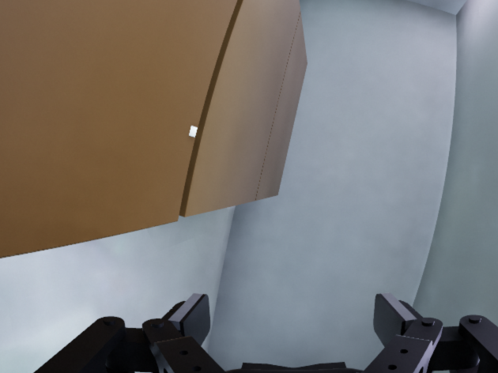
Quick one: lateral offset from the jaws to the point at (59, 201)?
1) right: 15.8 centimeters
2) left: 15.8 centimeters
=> 2)
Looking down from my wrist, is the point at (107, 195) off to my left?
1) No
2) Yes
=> 2)
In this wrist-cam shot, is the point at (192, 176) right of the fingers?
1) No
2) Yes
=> 1)
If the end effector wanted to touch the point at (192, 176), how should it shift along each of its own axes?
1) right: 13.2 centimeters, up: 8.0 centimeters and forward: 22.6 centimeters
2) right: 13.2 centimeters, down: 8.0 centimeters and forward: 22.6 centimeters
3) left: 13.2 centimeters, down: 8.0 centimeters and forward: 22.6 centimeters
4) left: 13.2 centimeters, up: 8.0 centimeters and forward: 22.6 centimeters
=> 4)
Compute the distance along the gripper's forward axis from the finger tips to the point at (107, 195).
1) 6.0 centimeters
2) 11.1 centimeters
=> 1)
